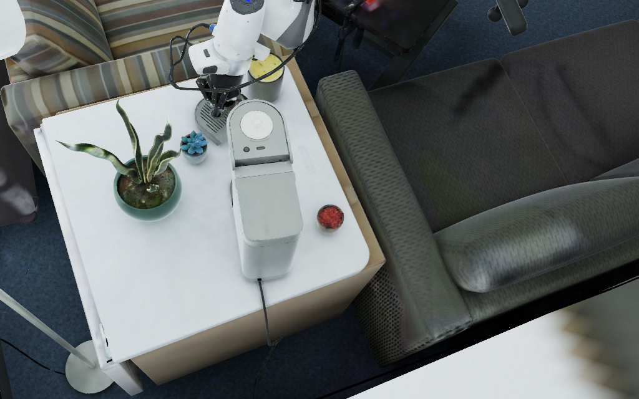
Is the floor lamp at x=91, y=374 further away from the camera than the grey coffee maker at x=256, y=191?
Yep
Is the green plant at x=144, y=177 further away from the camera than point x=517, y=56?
Nope
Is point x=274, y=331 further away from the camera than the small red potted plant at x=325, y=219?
Yep
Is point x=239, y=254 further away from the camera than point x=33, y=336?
Nope
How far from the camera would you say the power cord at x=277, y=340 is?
The depth is 1.40 m.
